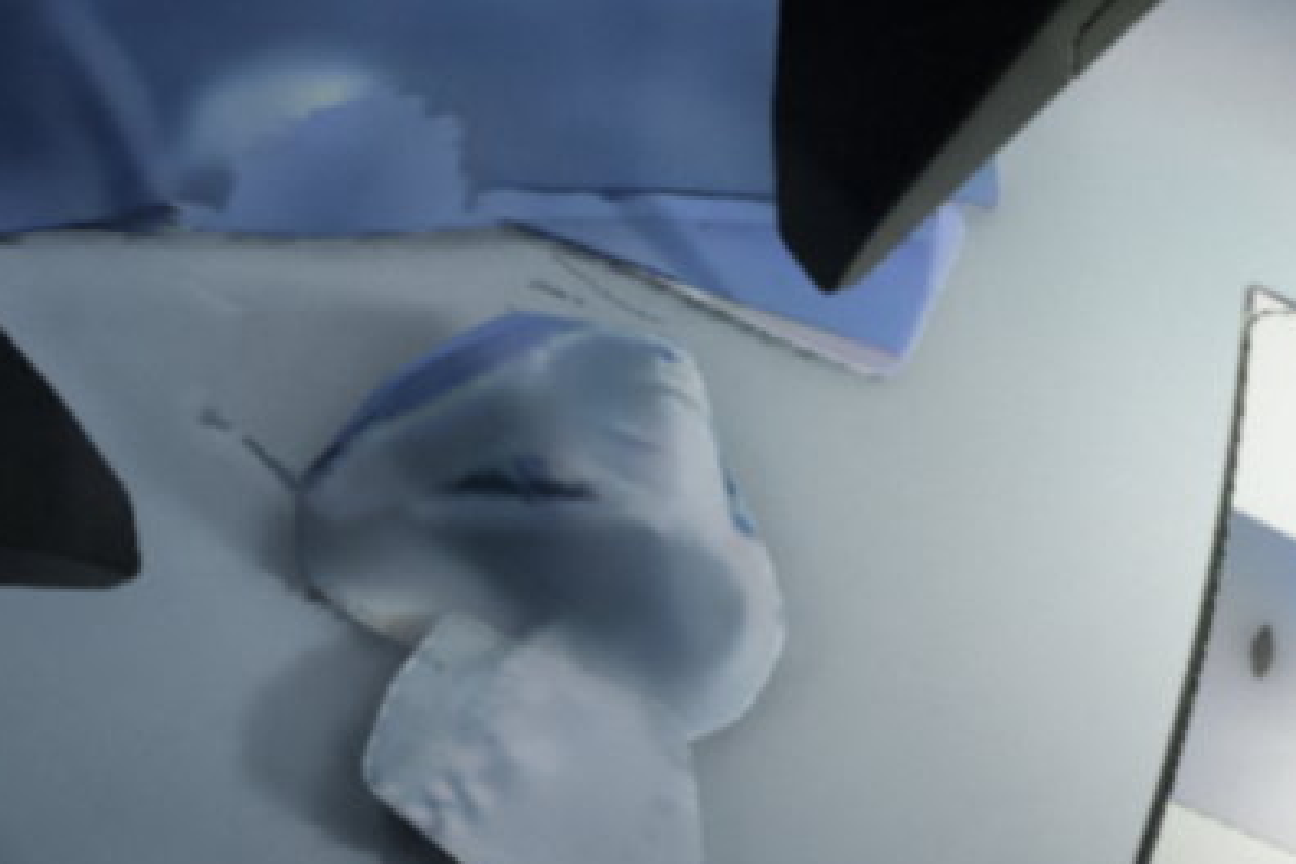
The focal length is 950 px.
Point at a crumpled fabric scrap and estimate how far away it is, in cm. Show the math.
Pixel: (518, 505)
Edge pixels: (382, 700), (771, 571)
Size in the image = sqrt((771 - 382)**2 + (700 - 571)**2) = 410 px
Actual size ~ 5.5 cm
Depth = focal length * actual size / size in the image = 950 * 5.5 / 410 = 12.7 cm
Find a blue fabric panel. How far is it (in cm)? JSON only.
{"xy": [774, 296], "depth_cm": 16.4}
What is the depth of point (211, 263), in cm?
17.0
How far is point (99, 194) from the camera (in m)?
0.174
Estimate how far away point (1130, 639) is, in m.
0.131
